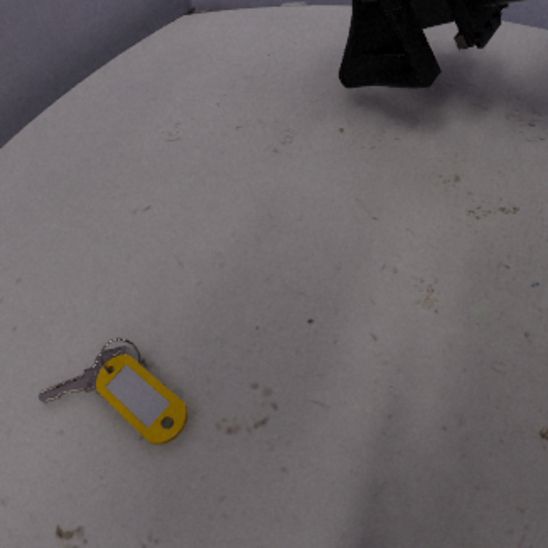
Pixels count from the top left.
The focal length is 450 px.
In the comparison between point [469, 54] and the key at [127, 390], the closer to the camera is the key at [127, 390].
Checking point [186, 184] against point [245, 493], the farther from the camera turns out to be point [186, 184].
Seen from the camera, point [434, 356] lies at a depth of 16.4cm.
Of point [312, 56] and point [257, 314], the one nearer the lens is point [257, 314].
